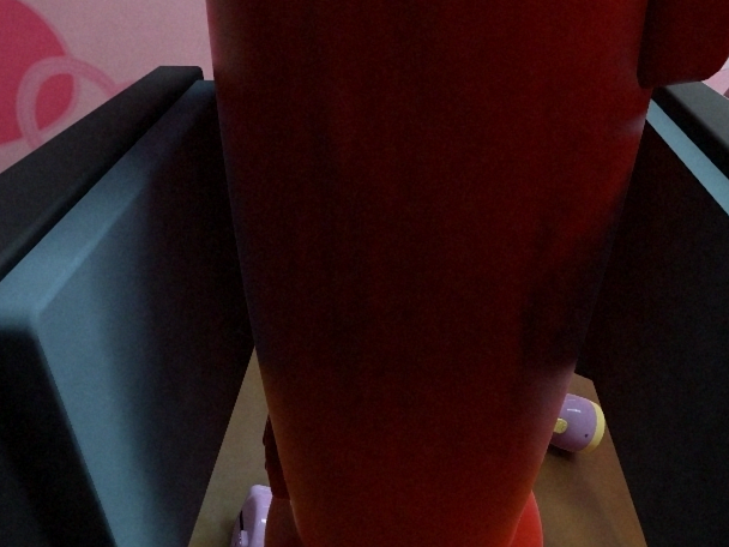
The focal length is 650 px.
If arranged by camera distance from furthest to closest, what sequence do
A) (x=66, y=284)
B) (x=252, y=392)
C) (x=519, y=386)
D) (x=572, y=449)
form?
(x=572, y=449)
(x=252, y=392)
(x=519, y=386)
(x=66, y=284)

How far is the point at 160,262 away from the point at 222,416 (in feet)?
0.069

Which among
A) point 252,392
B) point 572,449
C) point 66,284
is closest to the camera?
point 66,284

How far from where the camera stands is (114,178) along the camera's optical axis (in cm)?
4.4

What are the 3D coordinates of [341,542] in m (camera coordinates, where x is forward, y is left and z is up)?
(0.076, 0.003, -0.031)

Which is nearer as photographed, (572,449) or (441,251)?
(441,251)

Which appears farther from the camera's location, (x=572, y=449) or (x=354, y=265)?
(x=572, y=449)

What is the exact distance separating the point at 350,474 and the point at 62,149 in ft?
0.127

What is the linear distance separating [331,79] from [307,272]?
0.016 metres

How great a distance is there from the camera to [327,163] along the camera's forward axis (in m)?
0.042

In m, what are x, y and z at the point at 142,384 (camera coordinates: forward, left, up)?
(0.043, 0.014, -0.007)

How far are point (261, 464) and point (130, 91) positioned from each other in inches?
12.42

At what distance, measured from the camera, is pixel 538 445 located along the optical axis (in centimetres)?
6.7

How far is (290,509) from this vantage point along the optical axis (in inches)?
3.74

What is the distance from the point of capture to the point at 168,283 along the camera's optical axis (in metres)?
0.047

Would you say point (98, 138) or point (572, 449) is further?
point (572, 449)

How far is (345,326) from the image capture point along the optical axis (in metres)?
0.051

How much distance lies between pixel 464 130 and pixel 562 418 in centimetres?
51.0

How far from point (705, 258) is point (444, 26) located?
0.022 metres

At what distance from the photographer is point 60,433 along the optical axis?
0.035 meters

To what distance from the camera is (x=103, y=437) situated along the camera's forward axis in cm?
3.8

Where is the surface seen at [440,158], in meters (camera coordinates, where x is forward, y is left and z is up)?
(0.040, -0.005, 0.007)

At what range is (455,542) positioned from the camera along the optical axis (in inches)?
2.83
